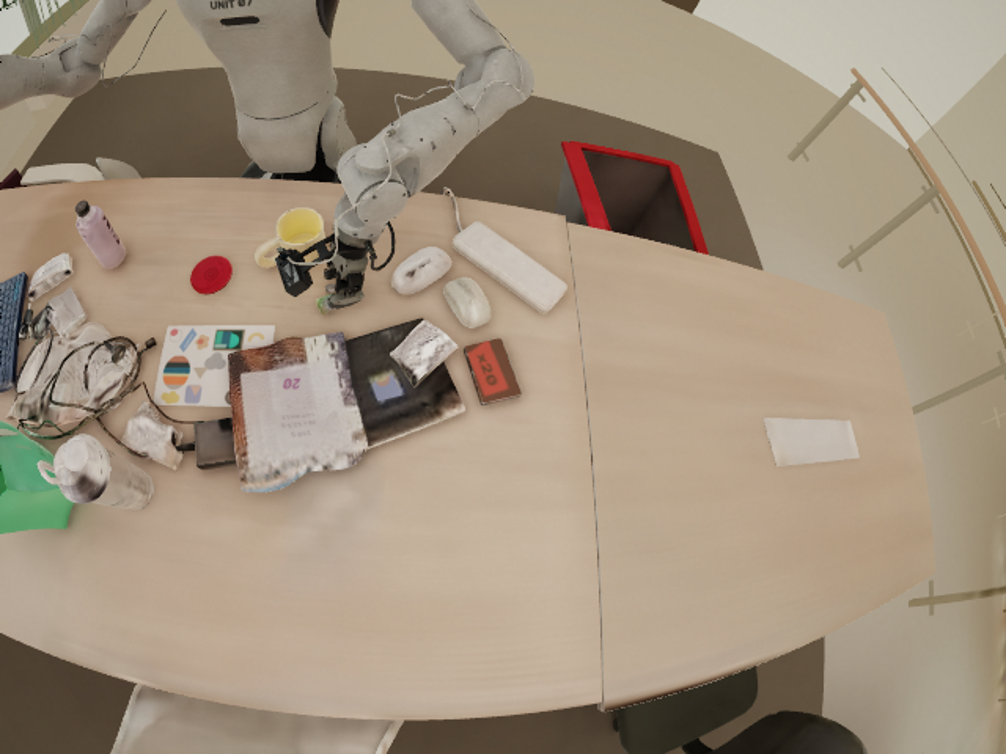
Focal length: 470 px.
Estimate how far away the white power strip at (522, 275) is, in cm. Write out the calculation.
Physical span ≈ 24.0 cm
Edges: (462, 231), (557, 301)
Span in pixels = √((557 − 462)² + (301 − 231)²) = 118 px
Distance = focal length × physical span ÷ span in pixels = 470 × 24.0 ÷ 118 = 95.6 cm
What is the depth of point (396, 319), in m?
0.837
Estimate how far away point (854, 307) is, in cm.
129.2
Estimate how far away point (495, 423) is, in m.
0.812
